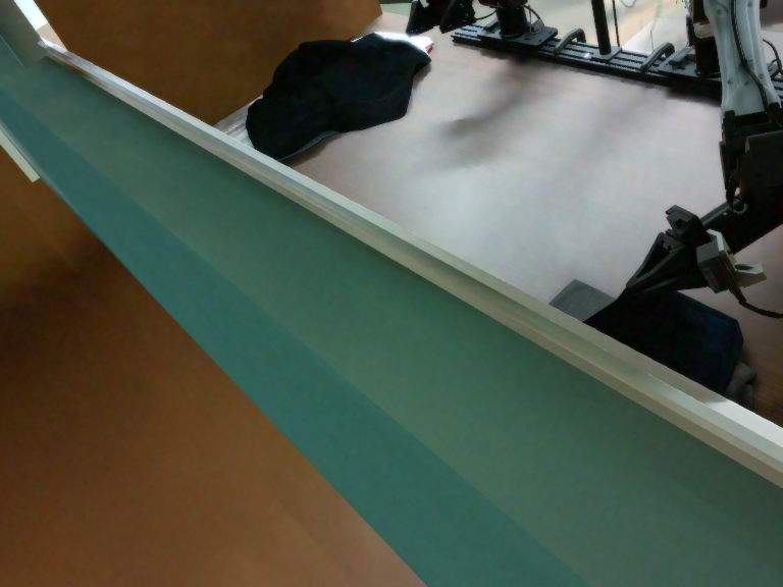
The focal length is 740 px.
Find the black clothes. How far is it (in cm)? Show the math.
Location: (363, 81)
Edges: (246, 117), (426, 54)
Apparent size = √((426 − 246)² + (117 − 54)²) = 191 px
Real size ≈ 45.9 cm
Depth = focal length × real size ÷ apparent size = 740 × 45.9 ÷ 191 = 177.8 cm
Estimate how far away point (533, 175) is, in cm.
133.8
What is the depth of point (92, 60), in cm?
167.0
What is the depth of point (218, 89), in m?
1.882
